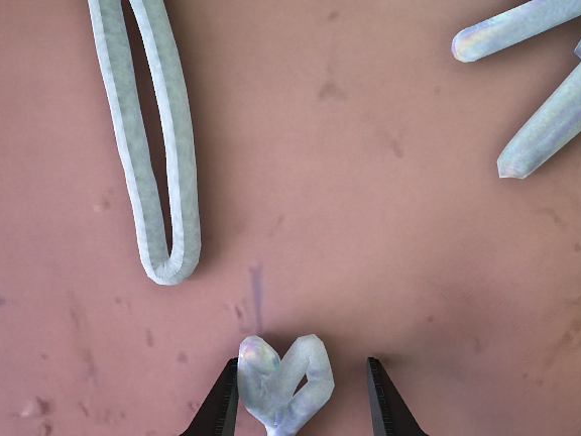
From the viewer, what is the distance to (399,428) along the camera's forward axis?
0.099m

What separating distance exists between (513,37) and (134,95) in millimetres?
91

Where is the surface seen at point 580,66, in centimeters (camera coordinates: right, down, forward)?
(6.9, -3.6, 10.1)

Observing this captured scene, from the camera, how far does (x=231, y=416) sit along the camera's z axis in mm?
111

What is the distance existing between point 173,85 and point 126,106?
0.043ft

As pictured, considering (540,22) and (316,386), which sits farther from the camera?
(316,386)

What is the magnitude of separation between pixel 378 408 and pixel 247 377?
36mm

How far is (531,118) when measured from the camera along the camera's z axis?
108 millimetres

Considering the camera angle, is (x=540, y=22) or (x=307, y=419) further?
(x=307, y=419)

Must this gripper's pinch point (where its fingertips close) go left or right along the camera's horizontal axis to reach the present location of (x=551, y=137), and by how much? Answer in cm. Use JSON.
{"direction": "right", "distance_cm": 6.0}

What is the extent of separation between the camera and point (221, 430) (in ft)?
0.325

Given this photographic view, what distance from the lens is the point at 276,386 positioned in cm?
12.4

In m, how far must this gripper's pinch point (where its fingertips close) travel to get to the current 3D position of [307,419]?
0.015

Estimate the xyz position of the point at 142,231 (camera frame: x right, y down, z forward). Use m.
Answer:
(-0.039, 0.004, 0.115)

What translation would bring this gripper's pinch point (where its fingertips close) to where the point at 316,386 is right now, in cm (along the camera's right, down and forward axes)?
(0.3, 0.5, -0.5)

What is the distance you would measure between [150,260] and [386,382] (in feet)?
0.232

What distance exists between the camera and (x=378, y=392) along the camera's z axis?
11.0cm

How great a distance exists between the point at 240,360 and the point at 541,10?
11.4cm

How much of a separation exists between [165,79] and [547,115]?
0.306ft

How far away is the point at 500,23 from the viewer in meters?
0.095

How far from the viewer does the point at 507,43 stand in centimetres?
9.7

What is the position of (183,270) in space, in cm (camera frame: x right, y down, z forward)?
(-2.9, 1.4, 11.7)

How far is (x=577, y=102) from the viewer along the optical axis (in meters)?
0.101

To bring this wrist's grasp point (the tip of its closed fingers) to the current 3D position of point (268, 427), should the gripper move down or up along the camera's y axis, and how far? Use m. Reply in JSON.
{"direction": "down", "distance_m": 0.019}
